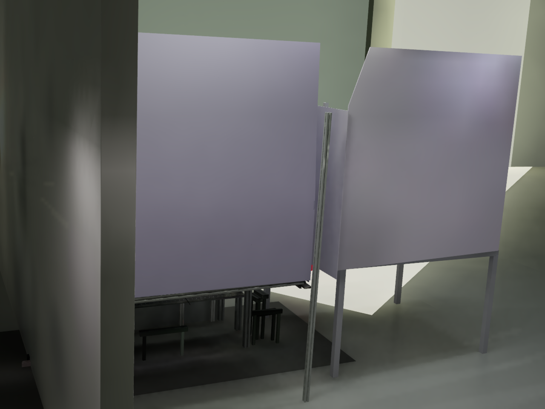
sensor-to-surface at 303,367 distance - 15.6 ft.
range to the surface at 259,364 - 15.6 ft.
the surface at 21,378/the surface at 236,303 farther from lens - The surface at 236,303.
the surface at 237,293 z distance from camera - 16.4 ft.
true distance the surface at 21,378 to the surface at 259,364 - 4.8 ft.
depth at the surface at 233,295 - 16.3 ft.
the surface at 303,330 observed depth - 17.6 ft.
